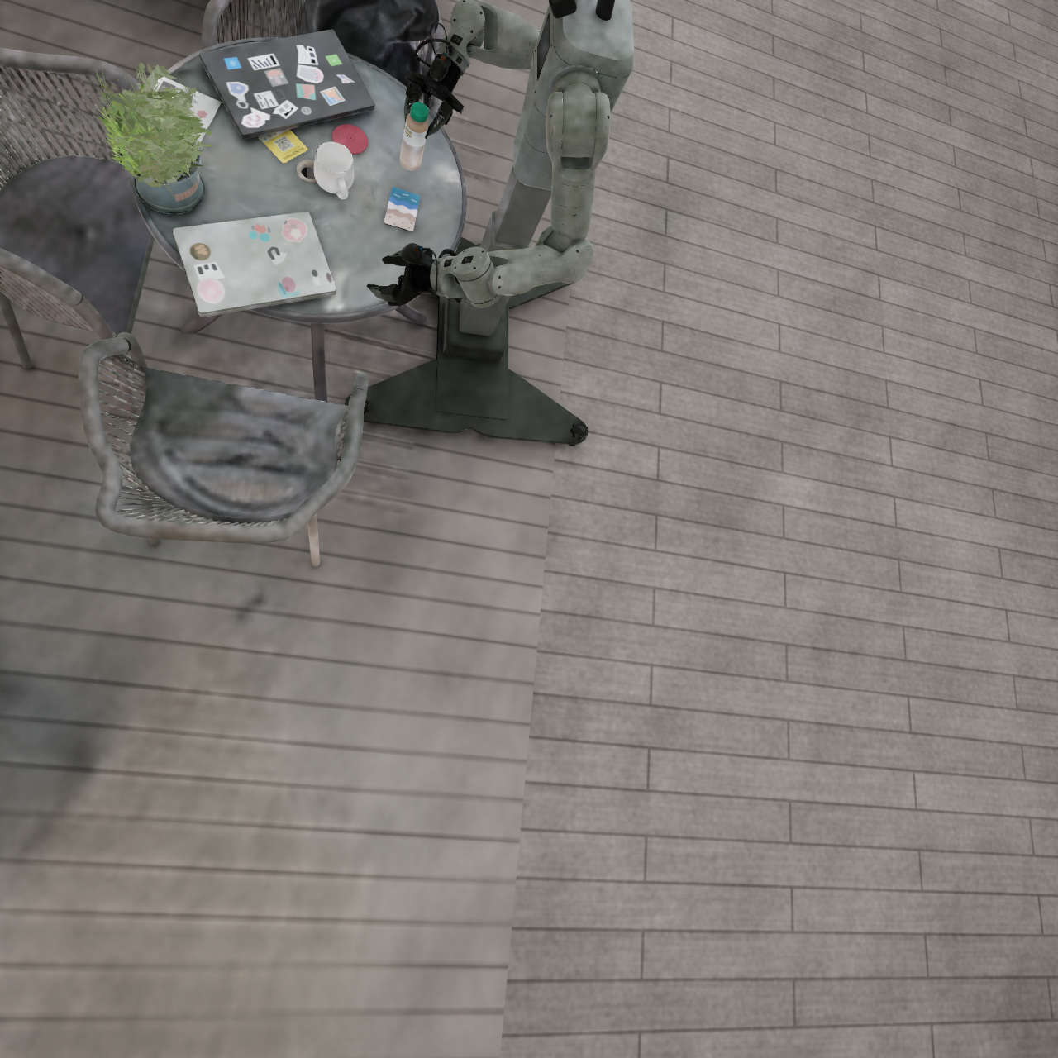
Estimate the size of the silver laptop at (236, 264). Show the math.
True size ≈ 31.4 cm
Endpoints: (185, 273), (323, 250)
Size in pixels = √((323 − 185)² + (273 − 250)²) = 140 px
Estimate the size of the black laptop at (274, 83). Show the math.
True size ≈ 35.7 cm
Endpoints: (219, 96), (354, 66)
Size in pixels = √((354 − 219)² + (96 − 66)²) = 138 px
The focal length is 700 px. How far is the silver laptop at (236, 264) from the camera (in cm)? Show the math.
Depth = focal length × true size / size in pixels = 700 × 31.4 / 140 = 157.0 cm
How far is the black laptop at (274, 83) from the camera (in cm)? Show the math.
Depth = focal length × true size / size in pixels = 700 × 35.7 / 138 = 181.1 cm
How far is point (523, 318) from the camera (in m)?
2.692
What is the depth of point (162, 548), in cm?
211.0
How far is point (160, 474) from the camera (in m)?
1.765
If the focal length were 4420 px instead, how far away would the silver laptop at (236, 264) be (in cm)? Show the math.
Depth = focal length × true size / size in pixels = 4420 × 31.4 / 140 = 991.3 cm
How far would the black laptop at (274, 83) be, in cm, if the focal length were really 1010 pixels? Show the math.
Depth = focal length × true size / size in pixels = 1010 × 35.7 / 138 = 261.3 cm
